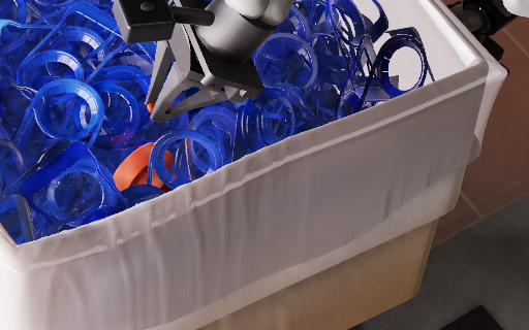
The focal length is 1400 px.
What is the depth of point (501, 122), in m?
2.536
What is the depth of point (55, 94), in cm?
127.9
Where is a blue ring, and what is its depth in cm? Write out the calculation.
Position in the image: (96, 100)
Opposite edges: (26, 110), (104, 115)
Span in pixels = sqrt((104 - 26)^2 + (115 - 110)^2) = 78 px
Actual span ≈ 7.0 cm
Distance from the camera = focal length * actual span / span in pixels = 1400 * 7.0 / 78 = 125.6 cm
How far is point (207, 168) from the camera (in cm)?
125.5
